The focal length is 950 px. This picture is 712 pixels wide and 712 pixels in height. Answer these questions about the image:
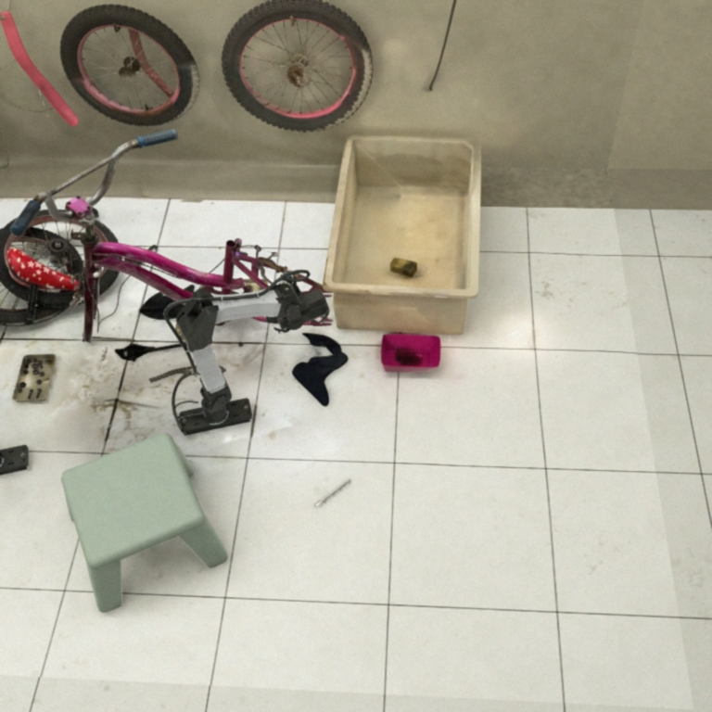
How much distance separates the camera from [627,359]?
2748mm

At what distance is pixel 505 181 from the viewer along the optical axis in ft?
10.689

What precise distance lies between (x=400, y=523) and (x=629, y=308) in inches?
40.10

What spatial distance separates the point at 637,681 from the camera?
7.080 feet

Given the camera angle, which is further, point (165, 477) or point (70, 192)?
point (70, 192)

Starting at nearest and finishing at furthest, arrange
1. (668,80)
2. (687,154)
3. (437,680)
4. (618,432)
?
(437,680) < (618,432) < (668,80) < (687,154)

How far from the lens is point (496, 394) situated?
105.72 inches

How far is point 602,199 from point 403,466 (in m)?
1.254

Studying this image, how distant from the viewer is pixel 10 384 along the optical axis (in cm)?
277.4

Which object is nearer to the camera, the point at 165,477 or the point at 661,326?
the point at 165,477

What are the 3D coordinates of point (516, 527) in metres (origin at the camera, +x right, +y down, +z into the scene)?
(0.411, 0.438, 2.418)

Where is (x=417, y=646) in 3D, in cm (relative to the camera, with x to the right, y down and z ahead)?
(14.5, 68.5, 222.9)

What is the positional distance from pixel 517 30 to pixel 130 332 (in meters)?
1.502

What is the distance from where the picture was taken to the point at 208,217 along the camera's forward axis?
3.198 m

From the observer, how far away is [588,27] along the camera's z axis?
2.868 meters

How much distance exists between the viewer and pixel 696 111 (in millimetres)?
3077

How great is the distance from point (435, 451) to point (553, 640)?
589mm
